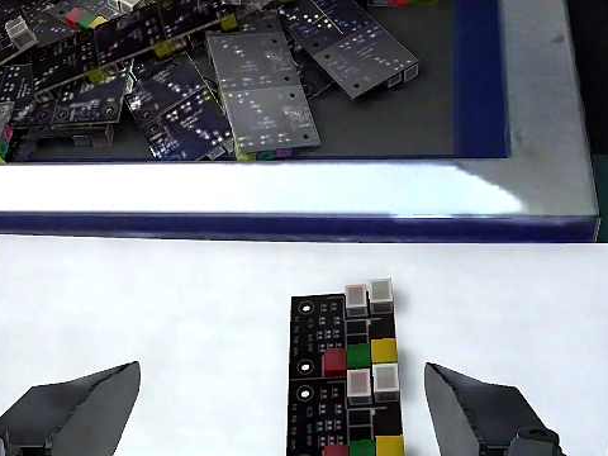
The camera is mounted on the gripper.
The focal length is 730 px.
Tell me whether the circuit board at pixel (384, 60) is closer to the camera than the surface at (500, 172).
no

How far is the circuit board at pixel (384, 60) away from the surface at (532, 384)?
17.8 cm

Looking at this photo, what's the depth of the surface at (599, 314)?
25.9 cm

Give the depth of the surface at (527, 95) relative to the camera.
31.7 cm

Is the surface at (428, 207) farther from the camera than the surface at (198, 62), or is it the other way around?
the surface at (198, 62)

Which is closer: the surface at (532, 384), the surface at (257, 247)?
the surface at (532, 384)

